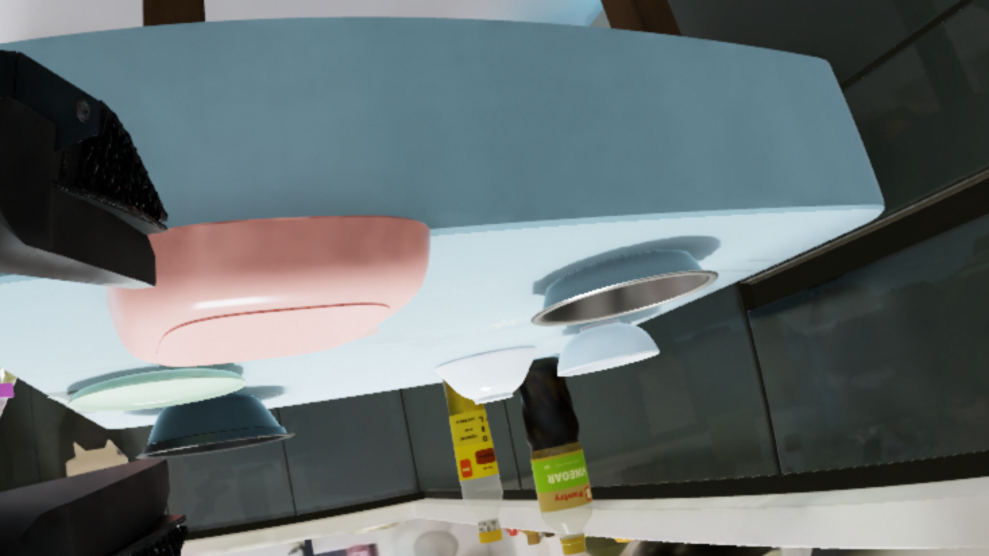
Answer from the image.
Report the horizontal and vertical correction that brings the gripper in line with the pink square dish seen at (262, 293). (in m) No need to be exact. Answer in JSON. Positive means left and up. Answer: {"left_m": -0.02, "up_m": 0.03}
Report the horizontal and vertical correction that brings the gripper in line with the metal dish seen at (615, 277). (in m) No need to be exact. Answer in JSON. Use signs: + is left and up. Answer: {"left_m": -0.17, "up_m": 0.05}
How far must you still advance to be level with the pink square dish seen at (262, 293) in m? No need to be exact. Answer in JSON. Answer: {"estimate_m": 0.04}
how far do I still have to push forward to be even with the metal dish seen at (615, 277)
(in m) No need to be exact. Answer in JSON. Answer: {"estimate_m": 0.20}
